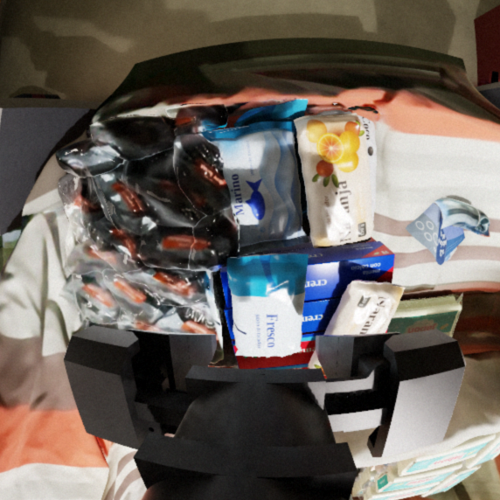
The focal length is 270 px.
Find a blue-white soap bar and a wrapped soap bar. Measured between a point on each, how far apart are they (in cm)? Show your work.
Blue-white soap bar: at (248, 170), depth ≈ 20.8 cm
Wrapped soap bar: at (274, 287), depth ≈ 18.9 cm
Difference across the image ≈ 9.2 cm
Depth difference = 20.8 - 18.9 = 1.9 cm
Straight-line distance = sqrt(difference across the image^2 + depth difference^2) = sqrt(9.2^2 + 1.9^2) = 9.4 cm
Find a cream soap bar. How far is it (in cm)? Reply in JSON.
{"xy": [338, 184], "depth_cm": 20.3}
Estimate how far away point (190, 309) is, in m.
0.24
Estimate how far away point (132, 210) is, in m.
0.20
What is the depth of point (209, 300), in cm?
23.7
